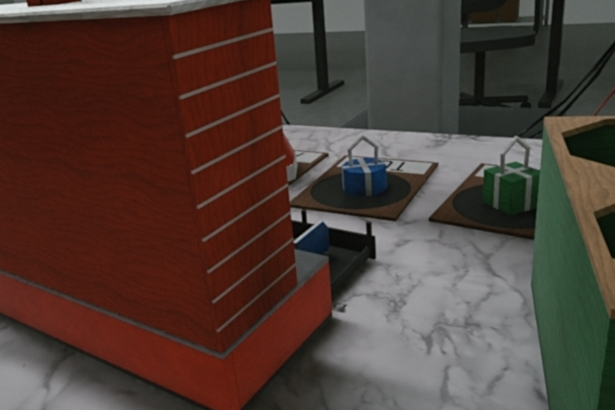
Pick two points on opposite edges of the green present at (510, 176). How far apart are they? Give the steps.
Physical size ≈ 6.9 cm
Endpoints: (509, 215), (513, 137)
Size in the image = √((513 - 509)² + (215 - 137)²) = 78 px
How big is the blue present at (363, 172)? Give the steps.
Physical size ≈ 6.3 cm
Endpoints: (362, 135), (365, 196)
Size in the image = √((365 - 362)² + (196 - 135)²) = 61 px
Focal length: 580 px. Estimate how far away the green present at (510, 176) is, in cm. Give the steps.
Distance from the camera = focal length · physical size / size in the image = 580 · 6.9 / 78 = 51.3 cm
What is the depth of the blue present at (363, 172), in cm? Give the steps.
Distance from the camera = focal length · physical size / size in the image = 580 · 6.3 / 61 = 59.9 cm
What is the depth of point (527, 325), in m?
0.39
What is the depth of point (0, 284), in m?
0.45
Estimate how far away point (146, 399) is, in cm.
36.0
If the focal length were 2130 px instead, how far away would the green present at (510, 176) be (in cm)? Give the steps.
Distance from the camera = focal length · physical size / size in the image = 2130 · 6.9 / 78 = 188.4 cm
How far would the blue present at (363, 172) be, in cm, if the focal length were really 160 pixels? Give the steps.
Distance from the camera = focal length · physical size / size in the image = 160 · 6.3 / 61 = 16.5 cm
